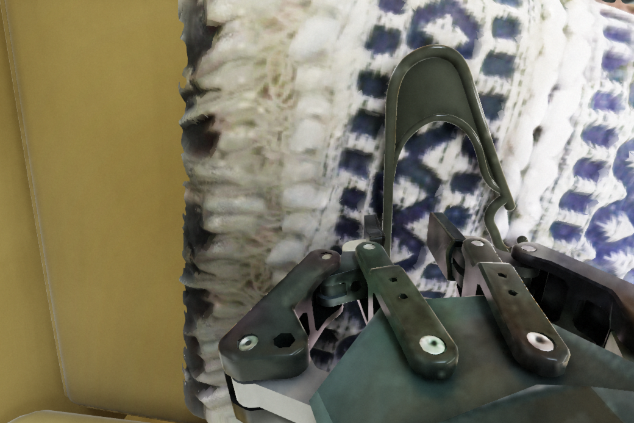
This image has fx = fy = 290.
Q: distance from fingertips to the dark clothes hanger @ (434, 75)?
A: 8.5 centimeters
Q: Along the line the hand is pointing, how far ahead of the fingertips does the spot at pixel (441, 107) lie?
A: 1.4 centimeters
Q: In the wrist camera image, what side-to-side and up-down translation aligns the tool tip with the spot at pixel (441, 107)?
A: right 1.9 centimeters, then up 6.7 centimeters
